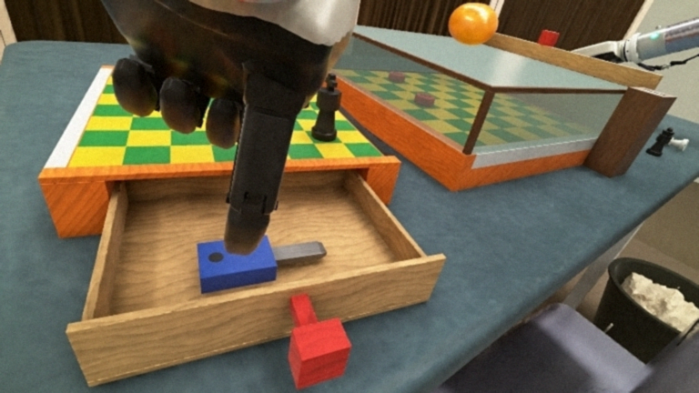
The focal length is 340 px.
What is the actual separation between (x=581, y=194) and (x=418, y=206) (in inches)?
8.69

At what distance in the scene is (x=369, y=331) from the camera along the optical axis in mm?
186

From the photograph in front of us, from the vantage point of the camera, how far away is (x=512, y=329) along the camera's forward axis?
0.79 metres

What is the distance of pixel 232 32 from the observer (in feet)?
0.30

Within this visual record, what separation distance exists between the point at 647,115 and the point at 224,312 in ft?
1.66

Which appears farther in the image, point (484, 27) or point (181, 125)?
point (484, 27)

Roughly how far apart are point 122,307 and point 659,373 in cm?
54.0

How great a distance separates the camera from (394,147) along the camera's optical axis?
404 mm

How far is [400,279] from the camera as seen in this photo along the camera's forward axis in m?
0.18

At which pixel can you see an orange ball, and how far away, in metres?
(471, 23), 0.520 metres

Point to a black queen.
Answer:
(665,137)

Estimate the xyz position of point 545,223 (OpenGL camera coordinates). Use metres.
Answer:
(0.184, -0.025, -0.319)

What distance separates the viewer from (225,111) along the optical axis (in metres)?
0.14

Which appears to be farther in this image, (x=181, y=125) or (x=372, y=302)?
(x=372, y=302)

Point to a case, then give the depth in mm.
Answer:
[495,93], 290 mm

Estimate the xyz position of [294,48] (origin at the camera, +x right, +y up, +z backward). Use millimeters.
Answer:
(-15, 41, -94)

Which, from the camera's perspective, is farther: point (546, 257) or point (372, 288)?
point (546, 257)

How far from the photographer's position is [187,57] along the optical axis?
123 mm

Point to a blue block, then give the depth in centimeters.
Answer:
(211,273), 17.9 centimeters

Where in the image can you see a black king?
(327, 120)

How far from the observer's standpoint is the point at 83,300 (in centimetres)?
17.2

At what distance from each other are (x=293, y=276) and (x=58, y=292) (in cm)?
11.9
